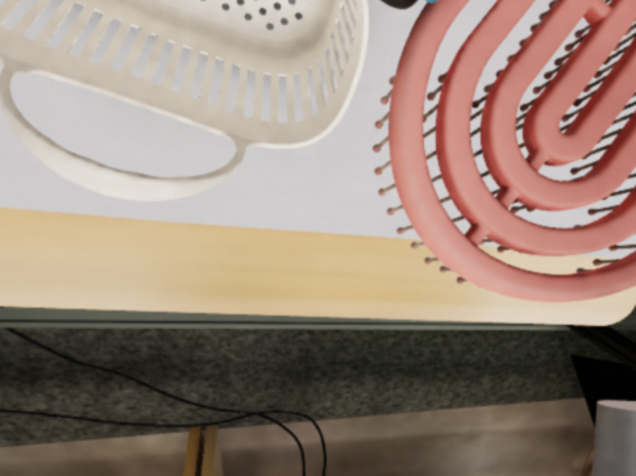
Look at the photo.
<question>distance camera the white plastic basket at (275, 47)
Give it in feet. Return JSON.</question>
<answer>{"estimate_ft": 1.2}</answer>
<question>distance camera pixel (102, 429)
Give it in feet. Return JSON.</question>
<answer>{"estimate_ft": 5.4}</answer>
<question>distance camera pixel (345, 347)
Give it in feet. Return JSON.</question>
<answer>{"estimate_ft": 5.0}</answer>
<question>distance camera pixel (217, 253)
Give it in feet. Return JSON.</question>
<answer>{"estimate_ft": 1.6}</answer>
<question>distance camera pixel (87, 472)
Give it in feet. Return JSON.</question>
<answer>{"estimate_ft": 5.8}</answer>
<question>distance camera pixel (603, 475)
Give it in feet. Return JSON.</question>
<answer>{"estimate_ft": 0.3}</answer>
